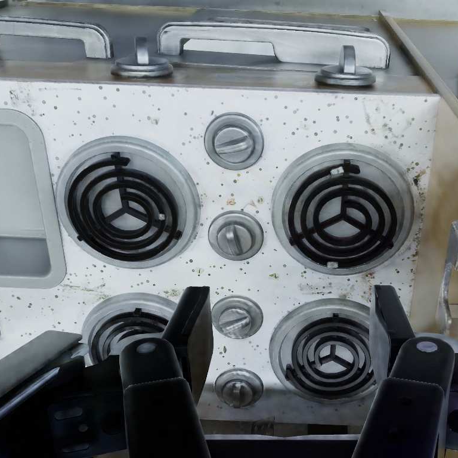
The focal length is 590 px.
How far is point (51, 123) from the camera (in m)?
0.529
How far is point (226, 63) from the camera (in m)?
0.607
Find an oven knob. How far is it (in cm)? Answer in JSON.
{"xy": [132, 62], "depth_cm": 54.4}
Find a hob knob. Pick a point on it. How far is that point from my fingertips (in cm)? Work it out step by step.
Where the fingertips would meet: at (291, 310), depth ≈ 18.0 cm
Hob knob: at (234, 240), depth ≈ 55.5 cm
Ahead = object depth - fingertip depth = 55.5 - 18.0 = 37.5 cm
Right of the fingertips ≈ -6.0 cm
Down from the fingertips ≈ -1.4 cm
Total distance = √(ahead² + right² + down²) = √(37.5² + (-6.0)² + (-1.4)²) = 38.0 cm
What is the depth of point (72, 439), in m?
0.125
